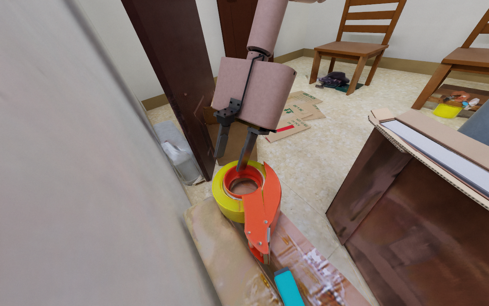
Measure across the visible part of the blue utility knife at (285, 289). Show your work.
Real size ~ 2.7 cm
Edges: (279, 292), (296, 285)
Size in the image = sqrt((296 - 279)**2 + (292 - 285)**2) = 18 px
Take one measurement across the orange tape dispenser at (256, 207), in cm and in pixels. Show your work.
Real size ~ 10.7 cm
Edges: (237, 222), (281, 189)
Size in the image = sqrt((281 - 237)**2 + (222 - 189)**2) = 55 px
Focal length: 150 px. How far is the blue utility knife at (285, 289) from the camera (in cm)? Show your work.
Depth = focal length * real size / size in the image = 150 * 2.7 / 18 = 22.5 cm
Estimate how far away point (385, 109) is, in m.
0.514
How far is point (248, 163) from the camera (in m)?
0.354
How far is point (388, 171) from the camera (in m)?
0.472
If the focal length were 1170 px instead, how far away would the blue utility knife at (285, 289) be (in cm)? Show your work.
Depth = focal length * real size / size in the image = 1170 * 2.7 / 18 = 175.5 cm
